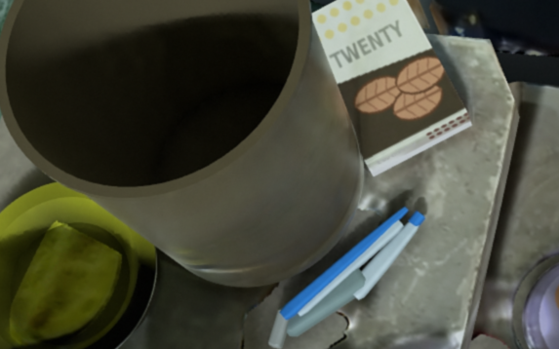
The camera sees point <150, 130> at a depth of 81 centimetres.
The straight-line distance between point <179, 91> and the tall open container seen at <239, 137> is 4 centimetres.
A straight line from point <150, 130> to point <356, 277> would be 14 centimetres long.
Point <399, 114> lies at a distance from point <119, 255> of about 17 centimetres.
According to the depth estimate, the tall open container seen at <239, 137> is 82 centimetres from the camera.
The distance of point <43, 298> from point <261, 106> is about 16 centimetres.
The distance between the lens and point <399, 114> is 78 centimetres.
